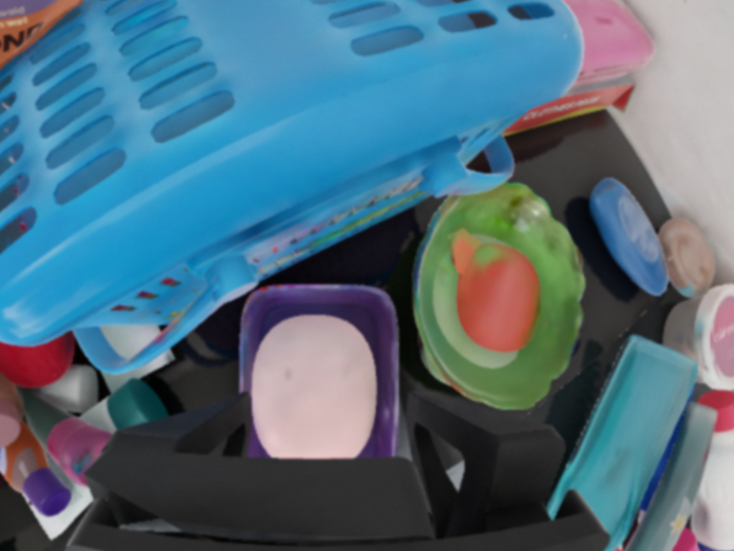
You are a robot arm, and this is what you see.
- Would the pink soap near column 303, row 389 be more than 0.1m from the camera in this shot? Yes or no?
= yes
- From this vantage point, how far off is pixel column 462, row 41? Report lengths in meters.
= 0.084
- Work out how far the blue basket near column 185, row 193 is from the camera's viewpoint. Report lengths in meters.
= 0.071
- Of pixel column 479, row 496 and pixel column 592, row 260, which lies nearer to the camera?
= pixel column 479, row 496
